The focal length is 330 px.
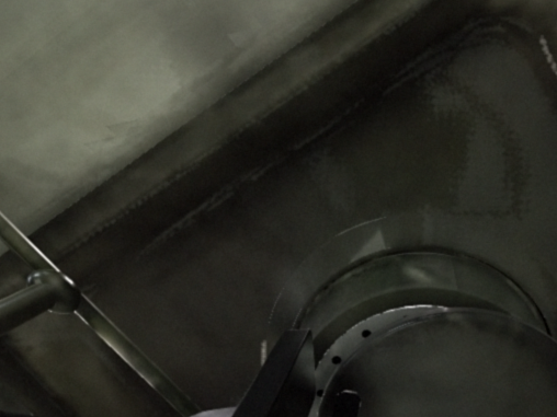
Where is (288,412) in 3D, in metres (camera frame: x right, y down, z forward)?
(0.004, 0.043, 0.071)

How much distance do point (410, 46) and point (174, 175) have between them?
79mm

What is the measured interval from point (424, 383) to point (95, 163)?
4.36 inches

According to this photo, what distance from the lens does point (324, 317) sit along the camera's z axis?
10.3cm

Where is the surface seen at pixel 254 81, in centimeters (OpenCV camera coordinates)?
(-0.3, -3.4, 9.8)

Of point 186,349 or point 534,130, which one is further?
point 186,349

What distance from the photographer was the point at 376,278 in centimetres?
9.8

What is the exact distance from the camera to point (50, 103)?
0.347ft

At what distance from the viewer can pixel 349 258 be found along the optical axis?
111 millimetres

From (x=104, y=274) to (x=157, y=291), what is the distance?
0.76 inches

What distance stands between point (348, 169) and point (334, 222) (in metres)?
0.019

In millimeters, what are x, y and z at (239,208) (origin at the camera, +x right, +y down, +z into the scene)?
(-10, 1, 130)

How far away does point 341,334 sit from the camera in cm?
9.7

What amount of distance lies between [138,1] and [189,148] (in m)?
0.034

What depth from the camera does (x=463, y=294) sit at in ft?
0.269

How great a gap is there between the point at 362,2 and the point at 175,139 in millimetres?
63

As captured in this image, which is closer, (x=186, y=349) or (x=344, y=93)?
(x=344, y=93)

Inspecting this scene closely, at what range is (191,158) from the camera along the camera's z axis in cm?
10.8

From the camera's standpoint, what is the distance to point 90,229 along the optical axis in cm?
12.3

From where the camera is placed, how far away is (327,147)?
11.5 centimetres
